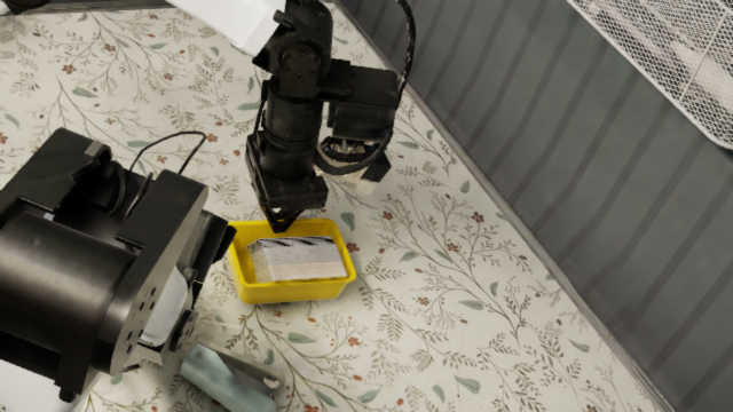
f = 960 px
The distance from the camera to the white mesh basket at (690, 117) is 87.2 centimeters.
The distance from the camera to pixel (584, 346) is 112.4 centimeters.
The distance from the camera to the stapler at (221, 383) is 91.9 centimeters.
The distance from the camera to pixel (455, 218) is 123.0 centimeters.
The distance from the camera to pixel (540, 214) is 125.2 centimeters.
The distance from the camera to pixel (180, 111) is 123.6 centimeters.
